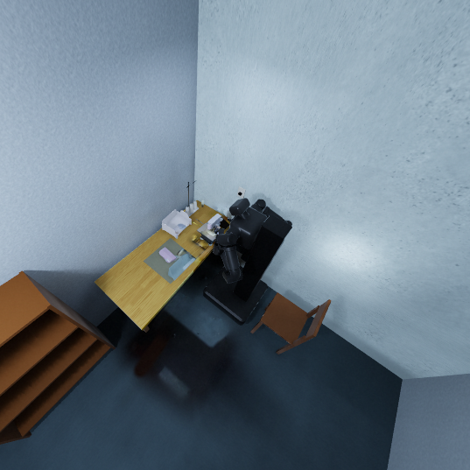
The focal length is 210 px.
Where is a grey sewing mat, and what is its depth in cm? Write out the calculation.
Position in the image: (154, 260)
Opposite edges: (156, 273), (181, 247)
Size in the image = sqrt((181 - 156)^2 + (273 - 247)^2) = 36 px
Physical size ≈ 33.6 cm
Depth = focal length * physical size / size in the image = 210 * 33.6 / 36 = 196.0 cm
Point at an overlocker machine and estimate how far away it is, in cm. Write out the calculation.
Position in the image: (208, 233)
Opposite edges: (202, 239), (223, 219)
Size in the image = sqrt((223 - 202)^2 + (239 - 219)^2) = 29 px
Physical size ≈ 28.6 cm
Depth = focal length * physical size / size in the image = 210 * 28.6 / 29 = 207.1 cm
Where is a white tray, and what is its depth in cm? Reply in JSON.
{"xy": [181, 219], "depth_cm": 224.0}
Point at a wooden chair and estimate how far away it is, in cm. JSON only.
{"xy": [284, 311], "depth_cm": 209.6}
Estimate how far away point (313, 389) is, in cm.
210.9
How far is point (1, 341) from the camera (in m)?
1.056
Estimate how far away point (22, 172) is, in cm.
102.1
